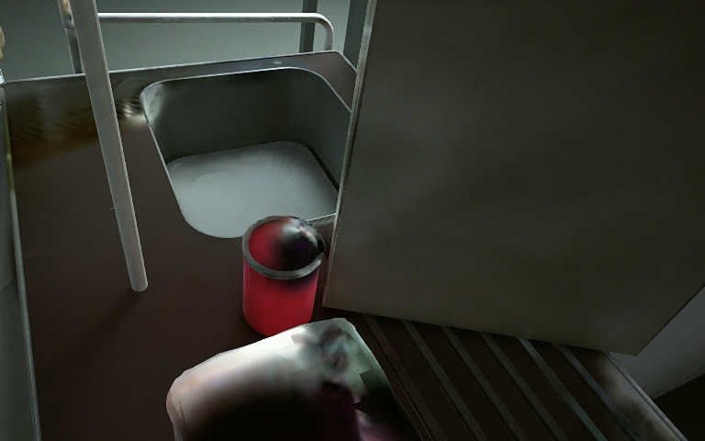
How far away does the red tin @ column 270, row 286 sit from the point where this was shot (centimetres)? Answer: ~52.5 centimeters
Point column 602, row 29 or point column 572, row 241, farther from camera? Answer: Point column 572, row 241
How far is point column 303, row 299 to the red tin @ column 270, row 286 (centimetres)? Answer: ~4.6 centimeters
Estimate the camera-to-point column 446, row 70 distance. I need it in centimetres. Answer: ~40.1 centimeters
